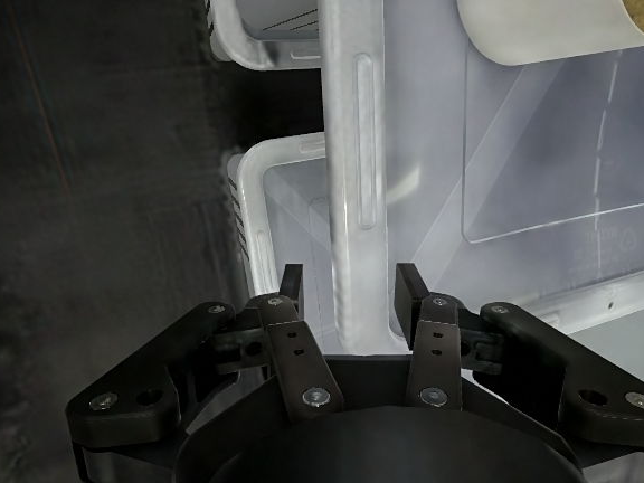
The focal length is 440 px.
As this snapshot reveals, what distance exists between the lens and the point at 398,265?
0.609 ft

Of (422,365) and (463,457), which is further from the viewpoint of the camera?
(422,365)

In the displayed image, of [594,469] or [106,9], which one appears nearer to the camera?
[594,469]

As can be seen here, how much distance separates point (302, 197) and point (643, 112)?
368 millimetres

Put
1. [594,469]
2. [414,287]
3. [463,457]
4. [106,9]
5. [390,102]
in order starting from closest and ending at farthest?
[463,457] → [594,469] → [414,287] → [390,102] → [106,9]

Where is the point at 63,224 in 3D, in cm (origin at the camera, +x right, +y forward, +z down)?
(-44.5, 75.2, -3.0)

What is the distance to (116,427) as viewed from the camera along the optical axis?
0.312 feet

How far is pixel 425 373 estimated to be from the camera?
0.101 metres

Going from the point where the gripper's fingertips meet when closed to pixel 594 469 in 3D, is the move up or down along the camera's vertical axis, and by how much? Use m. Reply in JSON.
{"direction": "down", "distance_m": 0.030}

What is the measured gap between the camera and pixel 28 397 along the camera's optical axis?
2.638 feet

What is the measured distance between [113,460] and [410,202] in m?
0.197

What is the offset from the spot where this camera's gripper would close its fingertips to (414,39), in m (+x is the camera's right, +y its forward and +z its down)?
(0.036, 0.034, -0.125)

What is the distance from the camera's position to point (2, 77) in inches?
26.36

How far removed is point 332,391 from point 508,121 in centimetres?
23.3

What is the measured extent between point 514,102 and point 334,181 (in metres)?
0.131

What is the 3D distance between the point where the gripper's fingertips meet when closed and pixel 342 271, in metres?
0.044

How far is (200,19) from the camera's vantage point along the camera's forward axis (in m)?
0.749

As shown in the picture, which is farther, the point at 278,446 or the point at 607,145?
the point at 607,145

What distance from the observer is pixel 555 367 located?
11.7 centimetres

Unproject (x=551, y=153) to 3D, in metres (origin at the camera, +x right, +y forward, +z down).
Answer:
(0.156, 0.295, -0.060)

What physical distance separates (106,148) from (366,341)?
0.667 meters

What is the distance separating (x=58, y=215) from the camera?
2.447 feet

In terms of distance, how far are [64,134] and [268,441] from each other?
2.637 ft

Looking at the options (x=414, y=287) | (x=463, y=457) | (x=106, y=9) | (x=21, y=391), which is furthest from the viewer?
(x=21, y=391)

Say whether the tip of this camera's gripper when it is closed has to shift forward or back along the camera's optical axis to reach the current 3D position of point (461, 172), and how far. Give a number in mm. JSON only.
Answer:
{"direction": "forward", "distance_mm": 66}

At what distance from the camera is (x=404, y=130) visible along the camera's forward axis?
0.239 meters

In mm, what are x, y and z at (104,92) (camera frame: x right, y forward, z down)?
(-360, 724, -248)
